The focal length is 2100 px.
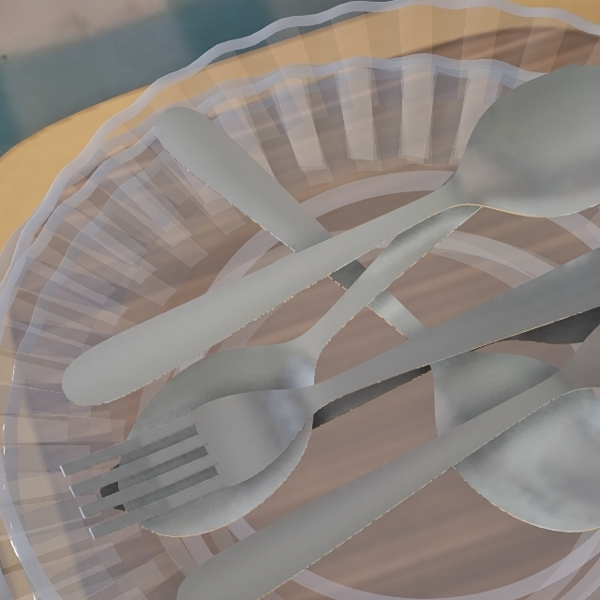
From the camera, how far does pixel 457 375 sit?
0.526 meters

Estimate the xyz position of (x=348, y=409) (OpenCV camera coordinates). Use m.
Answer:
(0.012, 0.028, 0.530)

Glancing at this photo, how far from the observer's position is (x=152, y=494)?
1.684 ft

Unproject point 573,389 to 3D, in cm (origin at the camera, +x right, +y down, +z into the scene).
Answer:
(6.7, 2.2, 51.4)

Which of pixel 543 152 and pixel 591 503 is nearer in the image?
pixel 591 503

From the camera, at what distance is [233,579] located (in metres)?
0.499

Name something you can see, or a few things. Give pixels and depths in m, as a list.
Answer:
- silver spoon [558, 153]: 0.544 m
- silver fork [343, 511]: 0.504 m

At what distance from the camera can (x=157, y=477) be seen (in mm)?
507

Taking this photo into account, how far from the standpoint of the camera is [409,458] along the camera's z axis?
20.03 inches

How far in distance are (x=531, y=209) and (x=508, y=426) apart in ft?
0.194

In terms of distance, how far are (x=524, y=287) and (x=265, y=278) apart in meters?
0.065

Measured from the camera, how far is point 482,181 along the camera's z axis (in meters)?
0.538

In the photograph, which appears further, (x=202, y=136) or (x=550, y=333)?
(x=202, y=136)

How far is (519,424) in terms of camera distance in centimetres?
52.1

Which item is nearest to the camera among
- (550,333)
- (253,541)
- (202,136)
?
(253,541)

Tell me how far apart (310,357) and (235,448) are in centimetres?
3.1

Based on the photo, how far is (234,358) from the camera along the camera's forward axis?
0.526 meters
